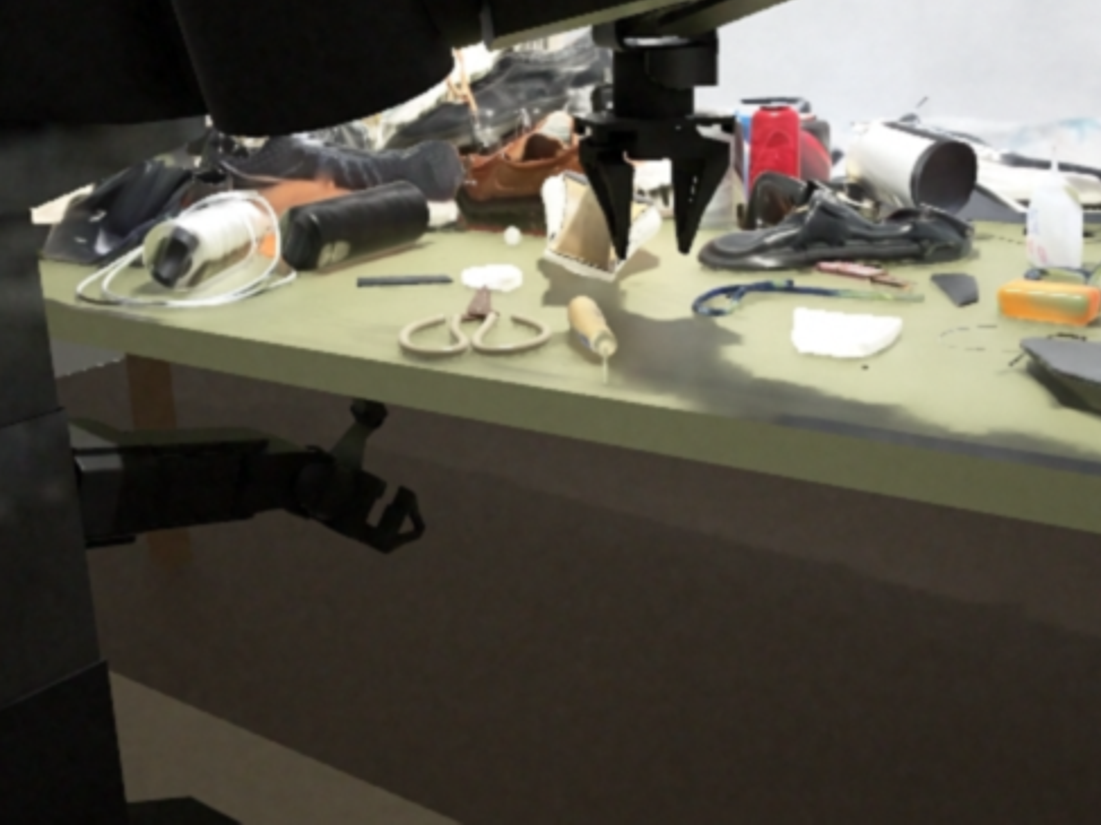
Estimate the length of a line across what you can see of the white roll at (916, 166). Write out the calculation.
Physical size ≈ 12.0 cm
Opposite edges: (845, 156), (976, 175)
Apparent size = √((976 - 845)² + (175 - 156)²) = 132 px
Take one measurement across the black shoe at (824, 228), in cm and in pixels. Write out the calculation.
Physical size ≈ 21.4 cm
Opposite edges: (725, 233), (972, 223)
Apparent size = √((972 - 725)² + (233 - 223)²) = 247 px
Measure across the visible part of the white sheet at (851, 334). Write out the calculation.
Physical size ≈ 6.6 cm
Opposite edges: (793, 329), (892, 339)
Apparent size = √((892 - 793)² + (339 - 329)²) = 100 px
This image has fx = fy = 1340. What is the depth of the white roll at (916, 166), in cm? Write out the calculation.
Depth = focal length · physical size / apparent size = 1340 · 12.0 / 132 = 121.8 cm
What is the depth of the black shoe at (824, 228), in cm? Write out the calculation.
Depth = focal length · physical size / apparent size = 1340 · 21.4 / 247 = 116.1 cm
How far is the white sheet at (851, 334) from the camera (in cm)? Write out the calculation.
Depth = focal length · physical size / apparent size = 1340 · 6.6 / 100 = 88.4 cm
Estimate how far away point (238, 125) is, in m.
0.605
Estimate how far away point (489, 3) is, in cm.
59.7
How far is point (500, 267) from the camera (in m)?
1.152
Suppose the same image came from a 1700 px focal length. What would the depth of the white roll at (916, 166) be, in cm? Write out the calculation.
Depth = focal length · physical size / apparent size = 1700 · 12.0 / 132 = 154.5 cm
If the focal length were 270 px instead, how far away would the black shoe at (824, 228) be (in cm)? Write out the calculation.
Depth = focal length · physical size / apparent size = 270 · 21.4 / 247 = 23.4 cm
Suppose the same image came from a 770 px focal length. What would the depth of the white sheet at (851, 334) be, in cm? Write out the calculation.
Depth = focal length · physical size / apparent size = 770 · 6.6 / 100 = 50.8 cm
